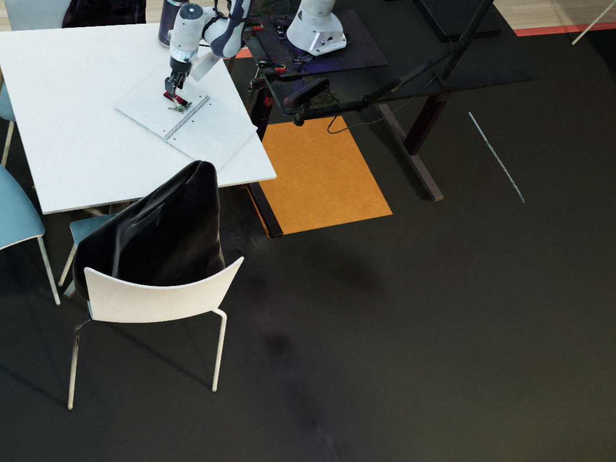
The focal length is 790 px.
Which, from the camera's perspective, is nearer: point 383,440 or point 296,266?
point 383,440

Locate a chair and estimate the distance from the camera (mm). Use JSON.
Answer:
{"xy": [179, 305], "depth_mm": 2398}

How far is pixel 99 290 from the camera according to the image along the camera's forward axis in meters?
2.283

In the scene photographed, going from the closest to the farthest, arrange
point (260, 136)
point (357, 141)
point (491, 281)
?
point (260, 136) → point (491, 281) → point (357, 141)

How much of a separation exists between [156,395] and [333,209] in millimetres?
1195

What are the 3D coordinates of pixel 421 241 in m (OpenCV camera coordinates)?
(0.519, 0.049, 3.618)

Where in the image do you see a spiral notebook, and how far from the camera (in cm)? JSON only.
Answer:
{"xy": [204, 139], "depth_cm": 264.4}

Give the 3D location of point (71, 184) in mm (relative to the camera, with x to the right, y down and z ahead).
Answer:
(-713, -140, 2402)

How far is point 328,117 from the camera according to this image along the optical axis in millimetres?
3919

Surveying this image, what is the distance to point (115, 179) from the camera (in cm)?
245.7

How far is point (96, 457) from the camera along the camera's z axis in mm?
2690

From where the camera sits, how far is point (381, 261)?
3489mm

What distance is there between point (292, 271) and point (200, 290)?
102.2 cm

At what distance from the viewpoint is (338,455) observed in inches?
114.97

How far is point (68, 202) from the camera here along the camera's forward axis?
236.2cm

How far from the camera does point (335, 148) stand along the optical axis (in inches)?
149.96

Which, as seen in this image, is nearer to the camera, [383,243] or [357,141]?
[383,243]

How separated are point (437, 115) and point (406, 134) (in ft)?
1.349

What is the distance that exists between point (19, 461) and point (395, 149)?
2218mm
